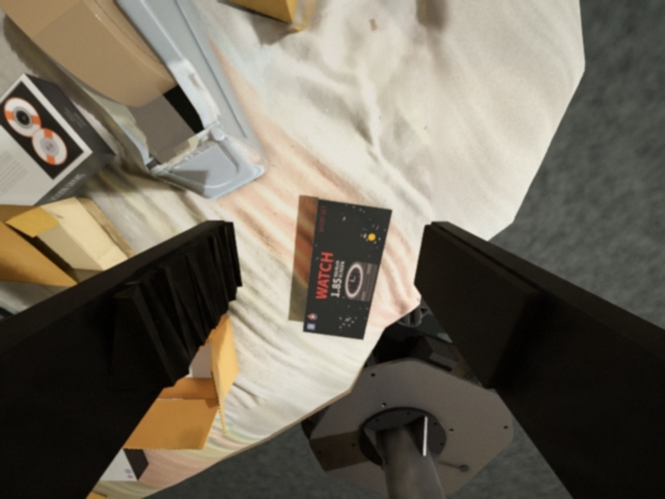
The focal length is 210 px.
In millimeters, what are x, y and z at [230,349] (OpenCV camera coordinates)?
(-170, 167, 354)

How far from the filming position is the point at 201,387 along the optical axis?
1.160ft

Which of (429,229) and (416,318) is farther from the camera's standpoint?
(416,318)

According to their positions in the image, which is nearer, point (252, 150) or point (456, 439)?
point (252, 150)

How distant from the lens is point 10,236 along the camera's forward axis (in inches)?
9.02

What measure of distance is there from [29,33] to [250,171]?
164mm

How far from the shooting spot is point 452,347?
0.711m

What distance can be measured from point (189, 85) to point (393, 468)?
0.810 m

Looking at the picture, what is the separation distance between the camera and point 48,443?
2.9cm

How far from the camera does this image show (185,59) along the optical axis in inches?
7.13

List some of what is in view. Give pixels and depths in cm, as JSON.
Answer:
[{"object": "black smartwatch box", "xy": [338, 229], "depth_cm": 27.3}]

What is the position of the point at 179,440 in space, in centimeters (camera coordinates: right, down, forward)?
(-20.9, 26.2, 29.1)

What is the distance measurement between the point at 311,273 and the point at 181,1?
0.318 metres

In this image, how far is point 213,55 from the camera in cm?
23.7

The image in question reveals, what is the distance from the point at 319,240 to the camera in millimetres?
278

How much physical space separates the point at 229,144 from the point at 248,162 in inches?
1.54

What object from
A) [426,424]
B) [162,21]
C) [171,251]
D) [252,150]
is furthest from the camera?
[426,424]

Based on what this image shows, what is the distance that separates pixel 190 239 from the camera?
5.9 centimetres
